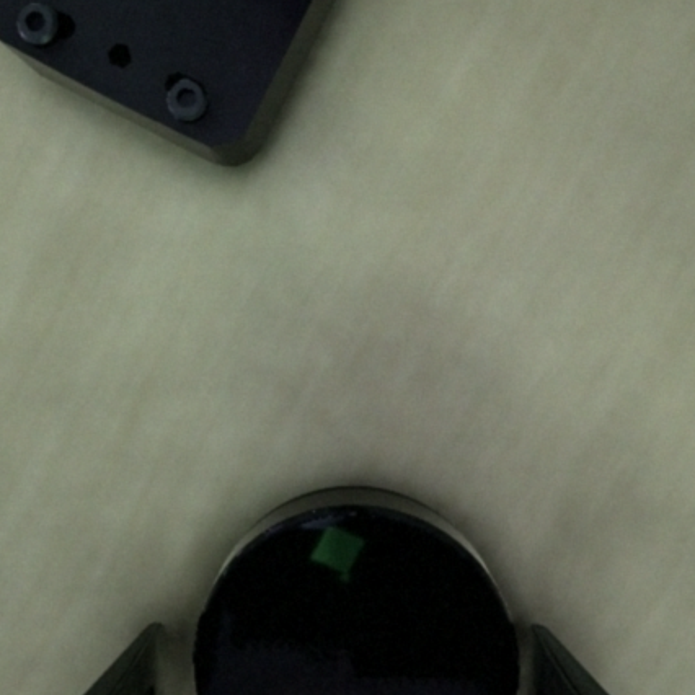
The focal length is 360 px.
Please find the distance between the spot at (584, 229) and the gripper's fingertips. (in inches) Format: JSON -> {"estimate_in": 5.1}
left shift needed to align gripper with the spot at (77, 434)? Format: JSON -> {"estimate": true}
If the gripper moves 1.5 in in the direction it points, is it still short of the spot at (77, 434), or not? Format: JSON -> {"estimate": false}
